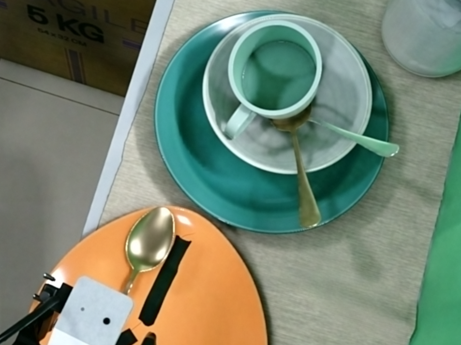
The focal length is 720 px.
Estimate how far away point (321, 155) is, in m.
0.73
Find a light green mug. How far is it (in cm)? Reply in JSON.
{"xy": [279, 77], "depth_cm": 74.7}
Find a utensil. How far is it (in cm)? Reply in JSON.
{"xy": [383, 151], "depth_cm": 68.2}
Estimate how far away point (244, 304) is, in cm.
73.5
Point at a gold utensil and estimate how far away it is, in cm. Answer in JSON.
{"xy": [305, 199], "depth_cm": 67.0}
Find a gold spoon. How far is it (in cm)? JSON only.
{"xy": [147, 235], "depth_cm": 74.3}
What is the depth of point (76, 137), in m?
1.55
